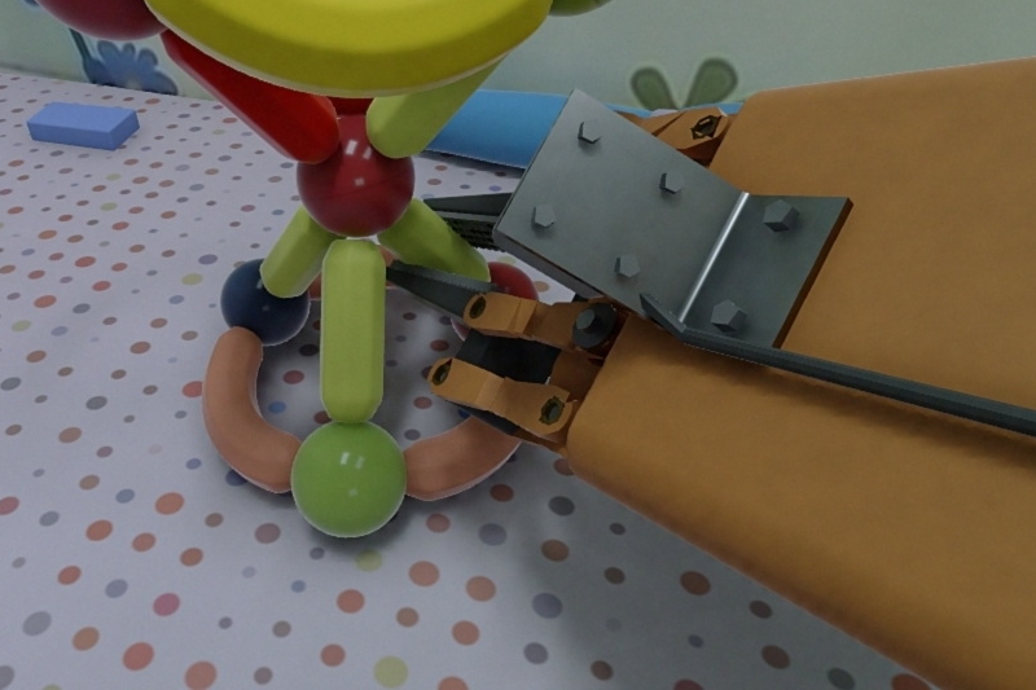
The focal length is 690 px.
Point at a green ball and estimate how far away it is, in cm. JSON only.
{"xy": [369, 488], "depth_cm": 19.2}
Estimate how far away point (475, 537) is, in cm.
21.0
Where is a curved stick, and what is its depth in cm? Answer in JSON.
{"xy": [460, 448], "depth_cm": 21.1}
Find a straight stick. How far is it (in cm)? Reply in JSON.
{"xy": [359, 348], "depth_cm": 19.7}
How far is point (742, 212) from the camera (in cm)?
11.4
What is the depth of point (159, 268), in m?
0.324
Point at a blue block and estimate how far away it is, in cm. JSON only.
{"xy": [97, 123], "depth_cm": 41.9}
